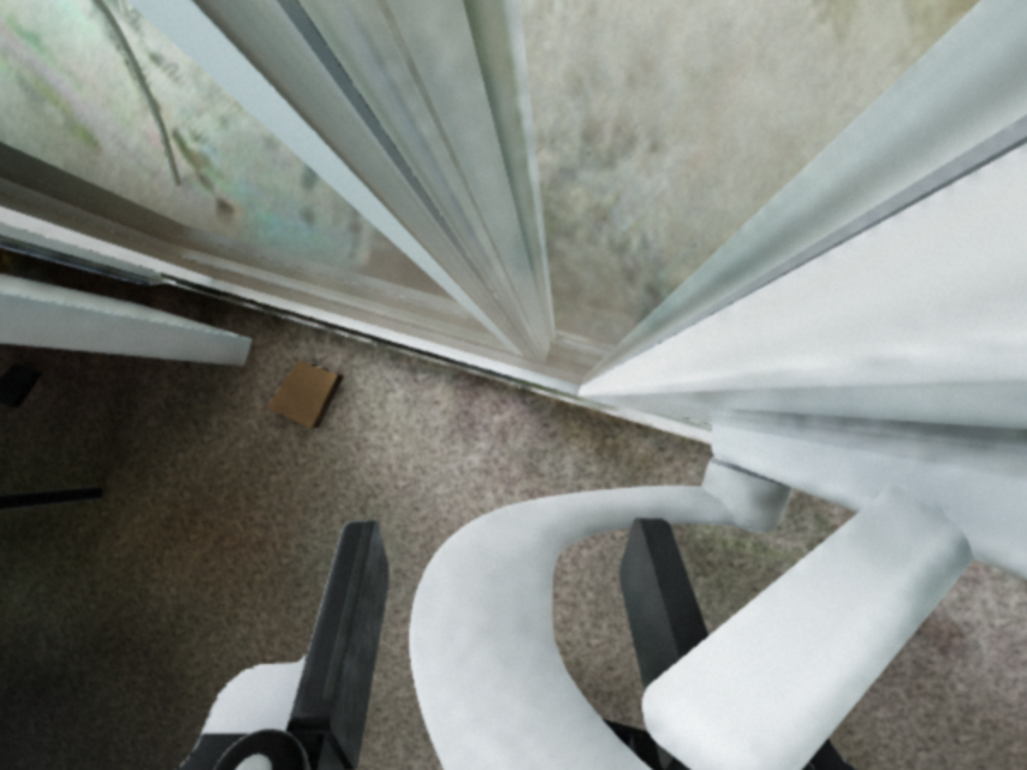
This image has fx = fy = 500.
**Width of the brown block @ [314, 401] please. [cm] Answer in a sentence.**
Side to side, the width of the brown block @ [314, 401] is about 11.3 cm.

